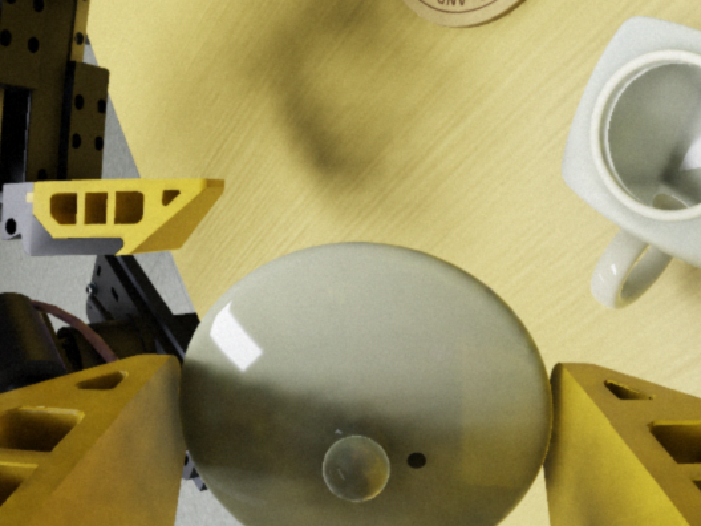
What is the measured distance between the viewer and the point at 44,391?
0.078m

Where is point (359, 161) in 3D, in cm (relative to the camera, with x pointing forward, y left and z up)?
(34.6, -0.4, 5.1)

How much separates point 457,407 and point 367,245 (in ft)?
0.078

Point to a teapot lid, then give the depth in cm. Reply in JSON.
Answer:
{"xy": [396, 469], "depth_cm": 8.9}

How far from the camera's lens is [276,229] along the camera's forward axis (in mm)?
396

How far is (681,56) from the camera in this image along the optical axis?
163mm

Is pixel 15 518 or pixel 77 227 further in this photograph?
pixel 77 227

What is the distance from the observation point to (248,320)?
0.088 meters

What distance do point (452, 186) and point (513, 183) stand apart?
3.2 cm

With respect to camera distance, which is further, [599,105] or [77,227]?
[77,227]

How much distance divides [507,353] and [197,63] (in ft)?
1.347

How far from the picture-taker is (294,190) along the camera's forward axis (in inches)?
15.08

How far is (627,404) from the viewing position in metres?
0.076

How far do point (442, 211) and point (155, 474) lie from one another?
0.241 meters

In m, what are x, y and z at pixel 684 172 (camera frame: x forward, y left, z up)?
(0.226, -0.118, 0.035)

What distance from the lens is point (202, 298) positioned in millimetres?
456

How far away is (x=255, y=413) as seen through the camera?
9.0 centimetres
